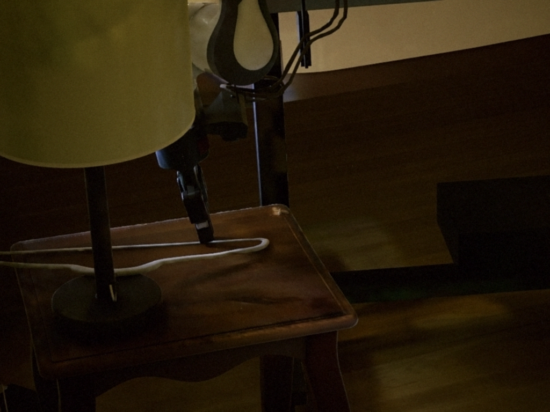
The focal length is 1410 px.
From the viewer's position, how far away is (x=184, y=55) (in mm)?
1695

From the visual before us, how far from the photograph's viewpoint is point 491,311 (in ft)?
9.352

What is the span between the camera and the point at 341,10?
2764 mm

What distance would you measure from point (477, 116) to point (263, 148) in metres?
1.383

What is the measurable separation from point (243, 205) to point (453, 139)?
0.634m

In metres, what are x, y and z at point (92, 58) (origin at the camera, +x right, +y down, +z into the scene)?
(-0.206, -0.167, 1.595)

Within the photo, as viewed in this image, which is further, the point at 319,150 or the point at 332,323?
the point at 319,150

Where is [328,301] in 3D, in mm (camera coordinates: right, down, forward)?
(71, 127, 1889)

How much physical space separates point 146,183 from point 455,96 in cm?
94.8

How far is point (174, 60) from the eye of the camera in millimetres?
1670

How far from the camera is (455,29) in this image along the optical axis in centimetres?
286.7

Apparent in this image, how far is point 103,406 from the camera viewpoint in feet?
8.539

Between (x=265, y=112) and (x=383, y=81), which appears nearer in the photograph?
(x=265, y=112)

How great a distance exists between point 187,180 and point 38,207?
4.752 ft

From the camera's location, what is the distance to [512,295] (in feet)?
9.536

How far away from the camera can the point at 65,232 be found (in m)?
3.244

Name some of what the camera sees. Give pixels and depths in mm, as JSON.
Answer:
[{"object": "clothes hanger", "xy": [134, 272], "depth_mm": 1924}]

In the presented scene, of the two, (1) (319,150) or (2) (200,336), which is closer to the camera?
(2) (200,336)
